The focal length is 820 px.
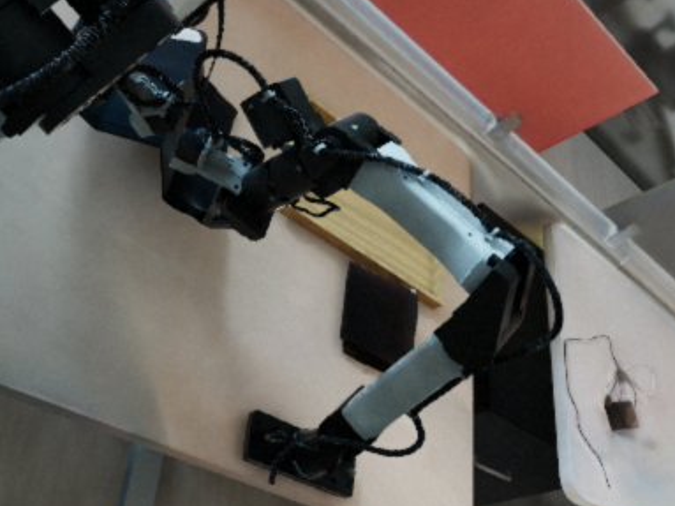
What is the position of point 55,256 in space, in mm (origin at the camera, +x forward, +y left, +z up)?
(995, 339, -5)

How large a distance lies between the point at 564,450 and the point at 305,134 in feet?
3.610

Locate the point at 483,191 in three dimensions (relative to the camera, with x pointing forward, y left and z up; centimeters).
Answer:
(199.7, -35.7, 15.0)

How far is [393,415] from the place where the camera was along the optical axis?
995mm

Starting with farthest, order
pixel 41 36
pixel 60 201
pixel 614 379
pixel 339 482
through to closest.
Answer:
pixel 614 379
pixel 339 482
pixel 60 201
pixel 41 36

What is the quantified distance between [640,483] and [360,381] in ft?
2.999

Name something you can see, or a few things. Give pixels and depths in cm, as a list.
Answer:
- wooden tray wall (385, 272): 143.5 cm
- folded black towel (390, 328): 137.5 cm

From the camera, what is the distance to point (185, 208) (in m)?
1.066

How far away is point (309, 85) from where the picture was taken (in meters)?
1.497

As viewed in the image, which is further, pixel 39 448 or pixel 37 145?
pixel 39 448

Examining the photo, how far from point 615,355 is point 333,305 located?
3.244 ft

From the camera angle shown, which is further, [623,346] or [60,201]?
[623,346]

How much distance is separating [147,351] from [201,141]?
0.279 m

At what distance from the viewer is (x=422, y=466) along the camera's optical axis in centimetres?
134.6

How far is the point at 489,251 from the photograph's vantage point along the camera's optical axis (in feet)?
2.795

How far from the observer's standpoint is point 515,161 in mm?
1920

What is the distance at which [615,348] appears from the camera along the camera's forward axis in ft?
6.654

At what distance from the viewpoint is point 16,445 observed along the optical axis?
1.638 metres
